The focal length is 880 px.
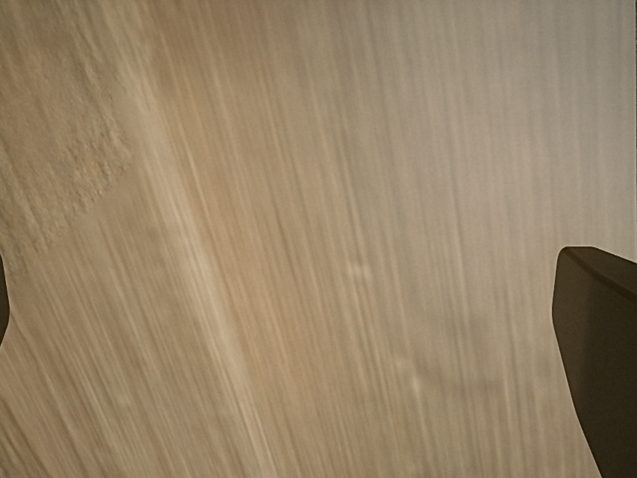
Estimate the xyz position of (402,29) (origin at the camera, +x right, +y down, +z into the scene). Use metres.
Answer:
(0.018, -0.046, 0.195)

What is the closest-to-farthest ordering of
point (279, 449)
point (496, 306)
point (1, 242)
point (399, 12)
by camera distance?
point (399, 12)
point (496, 306)
point (1, 242)
point (279, 449)

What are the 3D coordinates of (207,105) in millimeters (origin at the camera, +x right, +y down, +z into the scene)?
(-28, -33, 219)

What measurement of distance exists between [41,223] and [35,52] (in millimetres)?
55

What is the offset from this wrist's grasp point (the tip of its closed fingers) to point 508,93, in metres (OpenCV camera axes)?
(0.047, -0.039, 0.083)

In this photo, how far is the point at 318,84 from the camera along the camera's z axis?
8.18 inches

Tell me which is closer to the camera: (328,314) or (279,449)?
(328,314)

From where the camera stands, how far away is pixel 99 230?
25.3 cm

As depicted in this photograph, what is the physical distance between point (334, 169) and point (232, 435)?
112 mm

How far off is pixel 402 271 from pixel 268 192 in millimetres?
41

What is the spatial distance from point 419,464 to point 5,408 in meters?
0.149

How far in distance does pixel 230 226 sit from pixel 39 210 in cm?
5.9

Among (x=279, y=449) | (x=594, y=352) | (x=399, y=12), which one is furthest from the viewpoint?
(x=279, y=449)

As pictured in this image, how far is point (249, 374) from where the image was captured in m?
0.271

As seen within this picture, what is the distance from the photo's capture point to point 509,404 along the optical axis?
249 millimetres

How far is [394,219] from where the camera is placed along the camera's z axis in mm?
224

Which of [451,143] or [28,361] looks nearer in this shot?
[451,143]

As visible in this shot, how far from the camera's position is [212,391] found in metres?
0.280

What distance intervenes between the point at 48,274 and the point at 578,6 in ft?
0.565

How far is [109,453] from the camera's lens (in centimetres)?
31.3

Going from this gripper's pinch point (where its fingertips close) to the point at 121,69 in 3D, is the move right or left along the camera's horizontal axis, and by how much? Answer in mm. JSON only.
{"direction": "left", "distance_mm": 44}

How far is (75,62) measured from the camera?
8.77 inches

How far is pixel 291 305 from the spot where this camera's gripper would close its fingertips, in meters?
0.137

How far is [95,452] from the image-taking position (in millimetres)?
315

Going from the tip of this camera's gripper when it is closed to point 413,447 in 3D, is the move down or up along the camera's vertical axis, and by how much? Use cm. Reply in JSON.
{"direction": "down", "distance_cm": 5.8}

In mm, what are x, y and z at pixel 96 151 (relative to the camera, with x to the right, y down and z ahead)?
(-60, -24, 237)

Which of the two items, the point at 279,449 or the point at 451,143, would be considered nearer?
the point at 451,143
